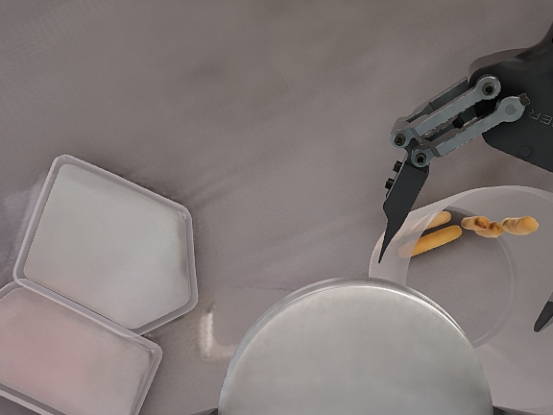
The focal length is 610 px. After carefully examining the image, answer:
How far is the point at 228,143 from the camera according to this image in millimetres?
385

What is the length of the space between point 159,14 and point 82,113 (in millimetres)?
80

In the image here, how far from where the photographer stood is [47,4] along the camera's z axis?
398 mm

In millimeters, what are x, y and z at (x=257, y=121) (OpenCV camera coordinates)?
(-12, -54, 384)

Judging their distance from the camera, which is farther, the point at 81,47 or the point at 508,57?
the point at 81,47

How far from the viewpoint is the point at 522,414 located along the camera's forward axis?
0.594 ft

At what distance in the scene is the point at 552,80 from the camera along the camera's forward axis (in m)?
0.253

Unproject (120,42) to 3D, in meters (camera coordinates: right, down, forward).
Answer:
(-0.099, -0.105, 0.393)

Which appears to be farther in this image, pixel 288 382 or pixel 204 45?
pixel 204 45

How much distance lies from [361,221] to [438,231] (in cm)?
4.7

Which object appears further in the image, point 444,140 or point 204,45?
point 204,45

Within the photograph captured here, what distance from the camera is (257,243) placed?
381 mm

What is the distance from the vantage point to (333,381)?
7.86 inches

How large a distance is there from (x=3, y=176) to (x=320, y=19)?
8.79 inches

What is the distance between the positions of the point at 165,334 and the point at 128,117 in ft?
0.453

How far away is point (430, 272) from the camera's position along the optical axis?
0.372 m

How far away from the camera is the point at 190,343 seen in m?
0.380
